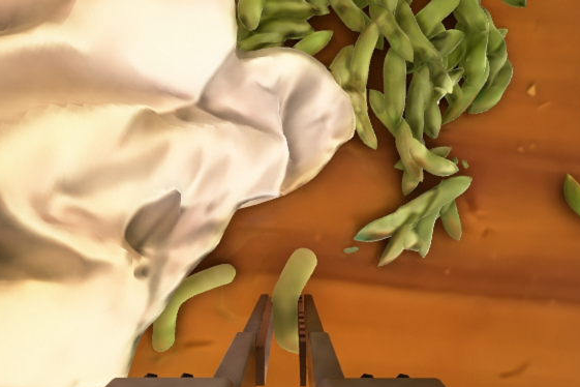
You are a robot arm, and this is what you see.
Operator: Move the jaws to point at the pod at (496, 92): how far each way? Roughly is fine.
Robot: Right by 0.12 m and up by 0.12 m
